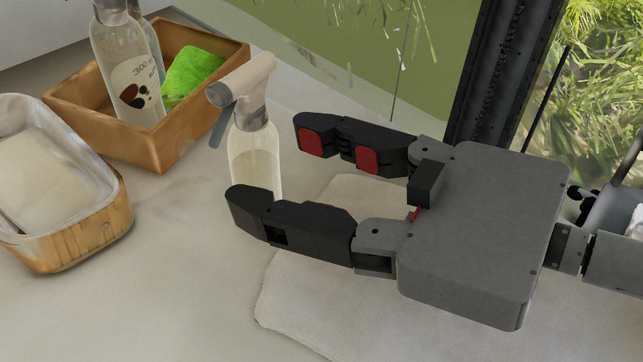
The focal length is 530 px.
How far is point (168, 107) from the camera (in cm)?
70.1
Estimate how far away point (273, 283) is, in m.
0.565
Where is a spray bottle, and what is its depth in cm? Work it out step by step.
Pixel: (122, 67)
Edge pixels: (103, 79), (154, 60)
Apparent size = √((154 - 103)² + (79 - 60)²) = 54 px
True size ≈ 6.1 cm
Depth = focal length × true size / apparent size = 530 × 6.1 / 54 = 59.9 cm
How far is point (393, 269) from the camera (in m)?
0.468
